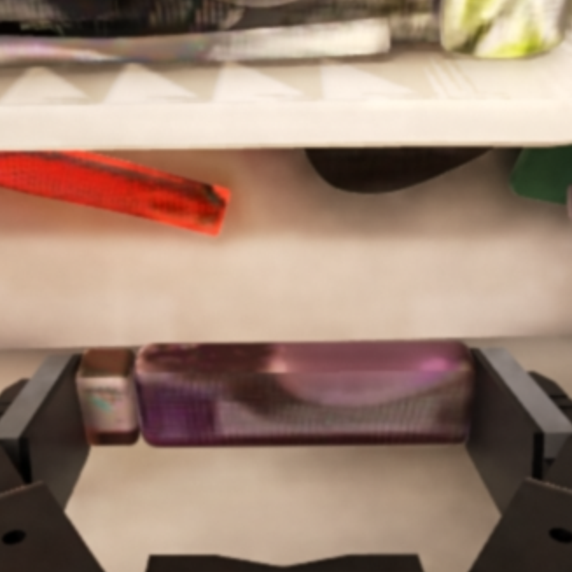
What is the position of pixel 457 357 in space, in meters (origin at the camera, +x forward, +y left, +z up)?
(0.141, -0.032, -0.013)

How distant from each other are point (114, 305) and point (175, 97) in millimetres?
94

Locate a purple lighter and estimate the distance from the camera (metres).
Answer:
(268, 415), 0.143 metres

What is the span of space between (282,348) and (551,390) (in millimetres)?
49

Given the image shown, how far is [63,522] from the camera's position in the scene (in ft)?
0.264

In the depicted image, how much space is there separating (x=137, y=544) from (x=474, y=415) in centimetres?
7.8

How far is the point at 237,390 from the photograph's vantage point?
13.9cm

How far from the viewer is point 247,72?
140mm

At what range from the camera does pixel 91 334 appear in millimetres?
215

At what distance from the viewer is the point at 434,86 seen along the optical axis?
133 millimetres

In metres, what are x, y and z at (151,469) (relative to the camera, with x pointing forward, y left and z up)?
(0.180, 0.033, -0.044)

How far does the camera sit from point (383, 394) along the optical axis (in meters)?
0.141

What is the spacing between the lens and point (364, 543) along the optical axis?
16.4cm

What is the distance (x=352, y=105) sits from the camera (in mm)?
127
